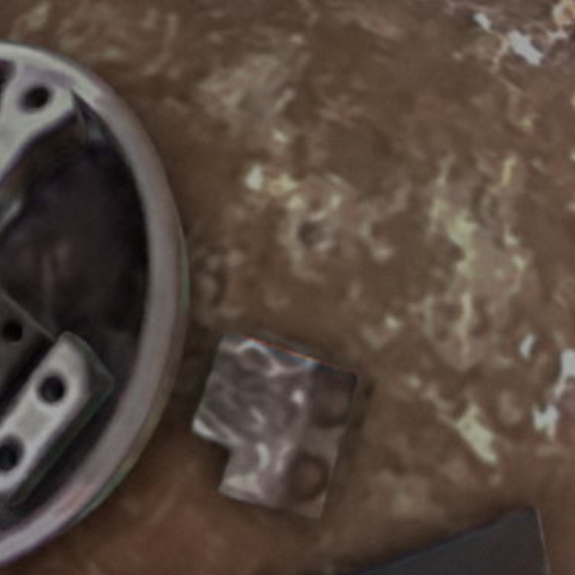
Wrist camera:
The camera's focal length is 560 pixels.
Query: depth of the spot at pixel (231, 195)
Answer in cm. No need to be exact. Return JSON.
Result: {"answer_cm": 15}
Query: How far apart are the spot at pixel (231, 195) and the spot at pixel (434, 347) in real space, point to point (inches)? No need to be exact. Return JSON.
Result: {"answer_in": 3}
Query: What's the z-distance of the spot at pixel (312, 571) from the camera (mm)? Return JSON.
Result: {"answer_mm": 131}
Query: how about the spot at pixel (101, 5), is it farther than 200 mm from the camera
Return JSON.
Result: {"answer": false}
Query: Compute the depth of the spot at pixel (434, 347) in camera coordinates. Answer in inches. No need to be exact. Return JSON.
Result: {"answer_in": 6}
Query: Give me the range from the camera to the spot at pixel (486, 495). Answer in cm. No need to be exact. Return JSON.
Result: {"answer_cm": 14}
